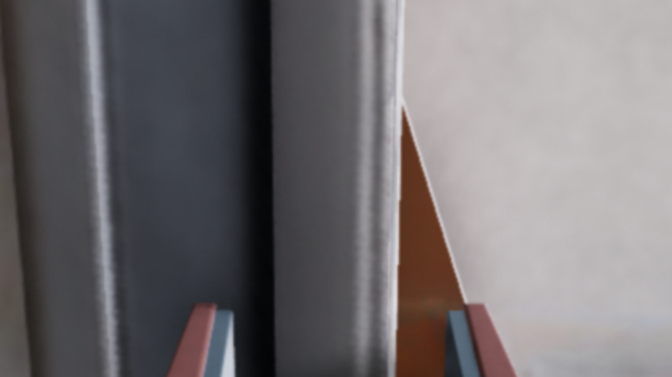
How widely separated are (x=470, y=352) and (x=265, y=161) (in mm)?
50

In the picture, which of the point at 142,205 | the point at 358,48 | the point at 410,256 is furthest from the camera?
the point at 410,256

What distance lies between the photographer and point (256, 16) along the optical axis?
196 millimetres

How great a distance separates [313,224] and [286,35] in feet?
0.111

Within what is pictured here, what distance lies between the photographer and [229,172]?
8.09 inches

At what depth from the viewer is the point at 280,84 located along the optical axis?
18.8cm

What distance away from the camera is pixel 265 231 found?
0.688 ft

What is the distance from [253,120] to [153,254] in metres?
0.032

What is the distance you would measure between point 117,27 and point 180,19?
11 millimetres

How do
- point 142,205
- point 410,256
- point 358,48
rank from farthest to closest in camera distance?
point 410,256 → point 142,205 → point 358,48

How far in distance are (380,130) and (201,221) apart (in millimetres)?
40

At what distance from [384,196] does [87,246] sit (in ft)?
0.190

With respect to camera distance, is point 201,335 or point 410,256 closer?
point 201,335

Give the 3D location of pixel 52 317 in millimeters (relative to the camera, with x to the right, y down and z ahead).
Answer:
(-55, 25, 220)

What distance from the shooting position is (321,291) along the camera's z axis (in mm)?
201

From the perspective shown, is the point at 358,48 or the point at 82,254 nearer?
the point at 358,48

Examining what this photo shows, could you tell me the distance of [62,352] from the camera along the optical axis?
8.73 inches

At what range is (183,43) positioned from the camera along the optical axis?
0.646 ft

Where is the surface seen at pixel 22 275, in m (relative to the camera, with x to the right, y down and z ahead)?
(-0.061, 0.017, 0.220)

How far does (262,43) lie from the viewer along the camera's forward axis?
7.77 inches

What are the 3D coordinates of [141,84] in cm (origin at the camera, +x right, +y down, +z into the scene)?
(-3.5, -1.9, 19.9)

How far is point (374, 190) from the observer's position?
19.5 cm

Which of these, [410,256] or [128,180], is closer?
[128,180]
